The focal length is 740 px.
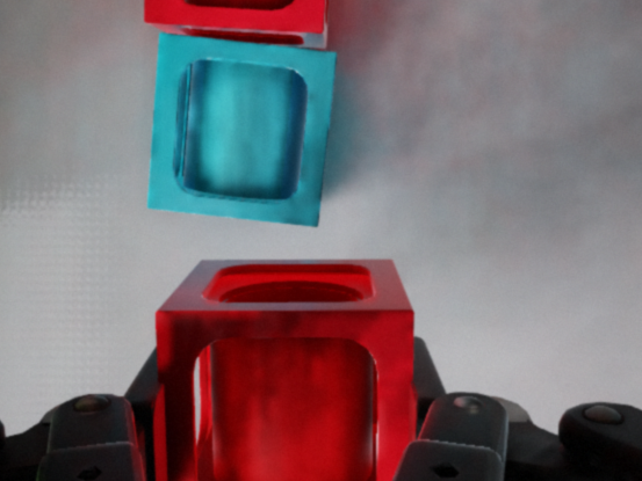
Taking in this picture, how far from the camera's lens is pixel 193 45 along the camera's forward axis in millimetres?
183

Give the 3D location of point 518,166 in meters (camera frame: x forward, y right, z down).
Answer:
(0.233, 0.062, -0.024)

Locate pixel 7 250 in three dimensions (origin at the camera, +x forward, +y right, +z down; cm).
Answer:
(23.8, -10.2, 0.3)

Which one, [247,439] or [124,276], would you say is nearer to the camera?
[247,439]

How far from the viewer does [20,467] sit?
10.5cm

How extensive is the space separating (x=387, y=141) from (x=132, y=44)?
0.277 feet

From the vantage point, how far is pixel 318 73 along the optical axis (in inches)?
7.24

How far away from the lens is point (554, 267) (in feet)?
0.781

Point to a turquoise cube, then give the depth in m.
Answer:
(258, 158), 0.194 m

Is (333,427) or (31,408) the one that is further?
(31,408)

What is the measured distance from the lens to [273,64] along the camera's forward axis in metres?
0.184

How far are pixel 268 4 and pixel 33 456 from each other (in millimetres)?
126

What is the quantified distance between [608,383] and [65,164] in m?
0.191

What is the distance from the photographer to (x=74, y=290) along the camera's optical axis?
241 millimetres

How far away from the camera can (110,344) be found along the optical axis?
9.59 inches

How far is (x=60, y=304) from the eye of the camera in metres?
0.241

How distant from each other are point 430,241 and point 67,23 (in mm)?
132

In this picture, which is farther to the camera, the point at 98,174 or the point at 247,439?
the point at 98,174
